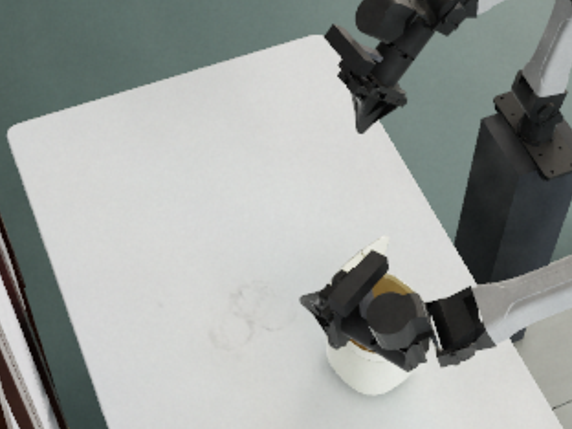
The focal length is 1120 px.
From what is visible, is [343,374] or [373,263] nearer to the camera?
[373,263]

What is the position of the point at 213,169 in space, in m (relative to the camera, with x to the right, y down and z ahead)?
(-0.124, -0.077, 1.936)

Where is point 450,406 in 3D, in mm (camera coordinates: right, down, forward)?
(246, 287, 1684)

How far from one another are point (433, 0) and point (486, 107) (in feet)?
4.66

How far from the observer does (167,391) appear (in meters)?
1.70

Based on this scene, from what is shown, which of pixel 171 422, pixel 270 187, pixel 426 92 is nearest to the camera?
pixel 171 422

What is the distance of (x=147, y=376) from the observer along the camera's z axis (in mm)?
1714

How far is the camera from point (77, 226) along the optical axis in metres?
1.87

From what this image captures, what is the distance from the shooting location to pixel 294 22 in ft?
10.26

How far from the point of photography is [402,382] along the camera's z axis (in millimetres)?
1706

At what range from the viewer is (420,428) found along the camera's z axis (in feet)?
5.46

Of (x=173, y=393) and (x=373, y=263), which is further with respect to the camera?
(x=173, y=393)

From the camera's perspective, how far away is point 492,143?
1.99 meters

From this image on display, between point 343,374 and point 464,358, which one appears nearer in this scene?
point 464,358

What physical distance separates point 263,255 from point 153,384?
279 millimetres

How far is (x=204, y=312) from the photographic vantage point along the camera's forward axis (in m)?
1.78

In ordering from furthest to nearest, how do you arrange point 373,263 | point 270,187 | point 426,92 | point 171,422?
point 426,92, point 270,187, point 171,422, point 373,263

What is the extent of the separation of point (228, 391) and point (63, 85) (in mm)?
1517

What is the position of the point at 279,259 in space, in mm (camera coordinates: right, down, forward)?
(-10, 73, 1832)

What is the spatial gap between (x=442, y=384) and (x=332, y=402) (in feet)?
0.56

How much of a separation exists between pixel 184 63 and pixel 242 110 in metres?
1.07

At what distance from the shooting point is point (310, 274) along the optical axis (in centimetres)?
181.6

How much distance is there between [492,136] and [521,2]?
51.82 inches
